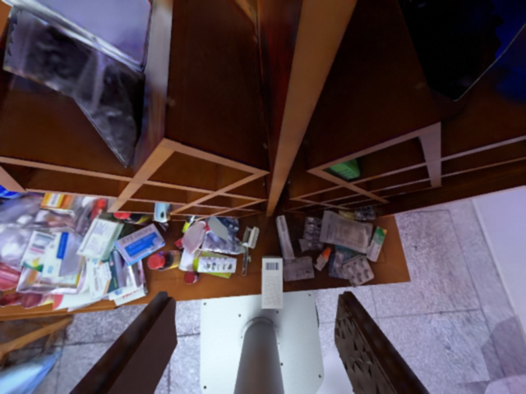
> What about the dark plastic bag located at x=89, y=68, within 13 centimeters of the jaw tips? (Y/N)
N
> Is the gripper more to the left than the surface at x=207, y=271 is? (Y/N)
N
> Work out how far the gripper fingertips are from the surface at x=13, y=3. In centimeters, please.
Roughly 29.1 centimeters.
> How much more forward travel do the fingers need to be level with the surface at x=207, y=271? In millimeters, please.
About 335 millimeters along the axis.
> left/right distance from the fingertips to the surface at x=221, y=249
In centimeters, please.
Maybe 10.2 centimeters left.
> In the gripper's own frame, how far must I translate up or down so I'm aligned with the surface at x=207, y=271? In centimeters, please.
Move the gripper 20.0 centimeters down.
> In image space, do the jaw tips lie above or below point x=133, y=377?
The jaw tips appear above point x=133, y=377 in the frame.
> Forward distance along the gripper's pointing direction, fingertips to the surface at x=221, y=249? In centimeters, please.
It's 34.7 centimeters.
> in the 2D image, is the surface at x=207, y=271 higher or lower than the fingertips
The surface at x=207, y=271 is higher in the 2D image.
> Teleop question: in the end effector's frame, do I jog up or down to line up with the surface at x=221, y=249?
You'd move down.
